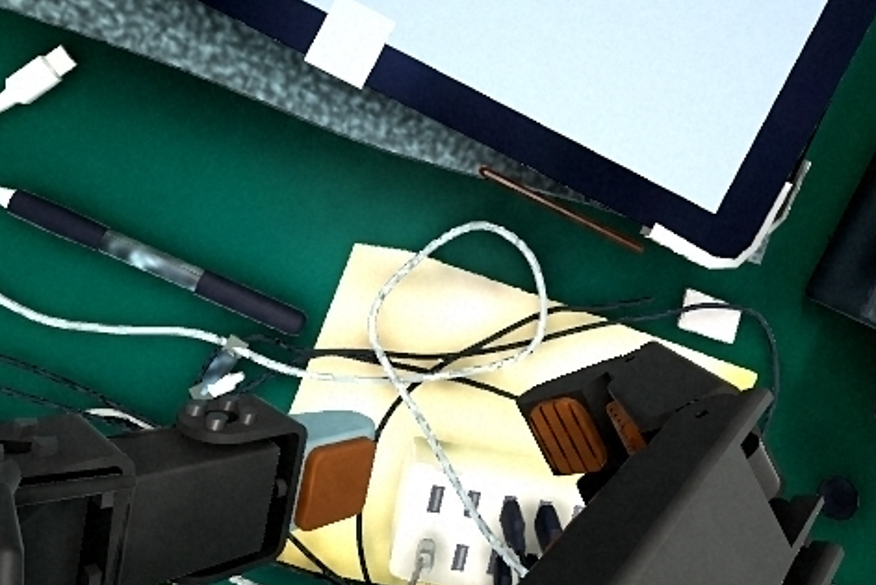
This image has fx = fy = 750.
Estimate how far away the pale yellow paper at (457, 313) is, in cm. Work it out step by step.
Real span ≈ 3.5 cm
Opposite edges: (444, 352), (471, 273)
Apparent span = √((471 - 444)² + (352 - 273)²) = 83 px
Depth = focal length · real span / apparent span = 750 · 3.5 / 83 = 31.6 cm
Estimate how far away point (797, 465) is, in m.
0.344
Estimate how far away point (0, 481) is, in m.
0.103
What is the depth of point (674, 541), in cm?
8.8
